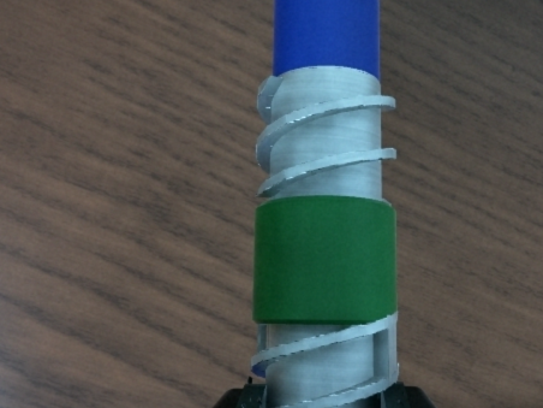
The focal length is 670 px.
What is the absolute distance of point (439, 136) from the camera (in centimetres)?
24.6

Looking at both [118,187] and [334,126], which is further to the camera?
[118,187]

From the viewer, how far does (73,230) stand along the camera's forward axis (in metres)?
0.230

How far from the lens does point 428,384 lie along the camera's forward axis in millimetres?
254

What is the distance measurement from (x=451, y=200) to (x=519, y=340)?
63 millimetres

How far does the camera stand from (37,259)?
0.750 feet

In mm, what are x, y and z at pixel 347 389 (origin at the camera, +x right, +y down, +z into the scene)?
(9, 23, 83)

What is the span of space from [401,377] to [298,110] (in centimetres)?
18.7

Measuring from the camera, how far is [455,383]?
0.256 m

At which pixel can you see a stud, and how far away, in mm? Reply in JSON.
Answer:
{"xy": [338, 293], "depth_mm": 84}

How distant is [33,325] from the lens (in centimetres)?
23.0

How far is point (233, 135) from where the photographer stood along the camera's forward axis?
23.4cm

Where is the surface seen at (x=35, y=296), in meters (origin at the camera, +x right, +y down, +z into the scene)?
(-0.079, 0.031, 0.230)

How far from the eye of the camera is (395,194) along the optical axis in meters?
0.245

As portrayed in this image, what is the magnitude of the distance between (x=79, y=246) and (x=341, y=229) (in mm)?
163

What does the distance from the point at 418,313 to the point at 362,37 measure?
0.175 metres

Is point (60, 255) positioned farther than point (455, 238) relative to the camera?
No
